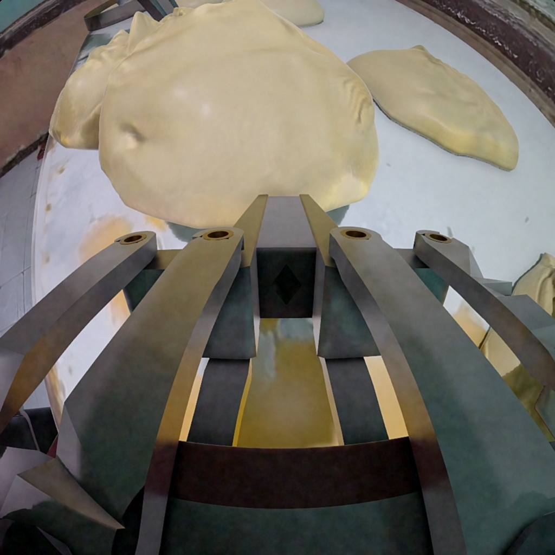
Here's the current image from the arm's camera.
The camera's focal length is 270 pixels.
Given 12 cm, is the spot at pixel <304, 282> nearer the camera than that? Yes.
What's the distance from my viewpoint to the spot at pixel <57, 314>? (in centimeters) 2.6 cm.
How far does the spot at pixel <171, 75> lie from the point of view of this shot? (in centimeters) 8.6 cm.
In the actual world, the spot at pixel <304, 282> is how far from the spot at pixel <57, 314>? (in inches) 2.0 in.
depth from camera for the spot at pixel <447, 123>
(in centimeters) 21.8 cm.
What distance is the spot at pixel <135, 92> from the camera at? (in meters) 0.090 m.
